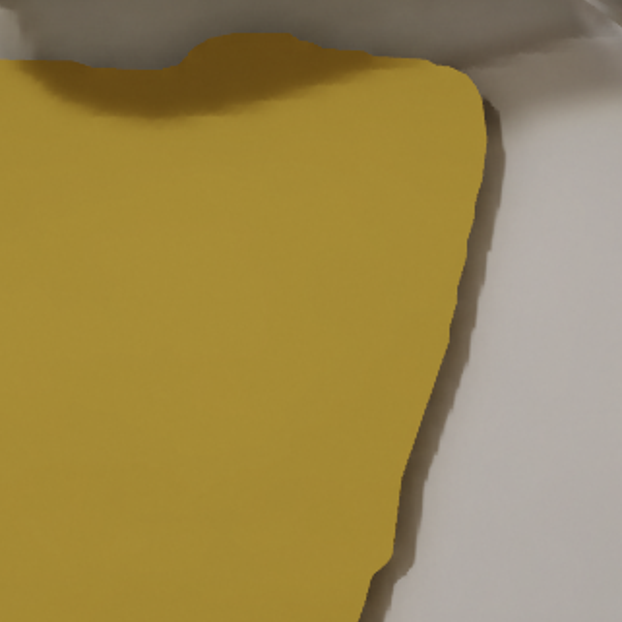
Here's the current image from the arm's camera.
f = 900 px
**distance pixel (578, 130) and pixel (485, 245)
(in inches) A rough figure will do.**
Around 1 inch.

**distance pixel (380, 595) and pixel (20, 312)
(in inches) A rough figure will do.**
Around 3 inches.

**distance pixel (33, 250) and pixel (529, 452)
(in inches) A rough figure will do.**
Around 4 inches.

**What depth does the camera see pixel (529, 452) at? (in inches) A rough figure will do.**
About 6 inches.

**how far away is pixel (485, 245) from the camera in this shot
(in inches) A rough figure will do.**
I'd say 6 inches.

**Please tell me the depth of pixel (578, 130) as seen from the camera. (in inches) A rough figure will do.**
6 inches.

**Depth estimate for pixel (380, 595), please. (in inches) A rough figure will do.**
6 inches or so.

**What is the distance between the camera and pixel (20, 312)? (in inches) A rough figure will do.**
6 inches.

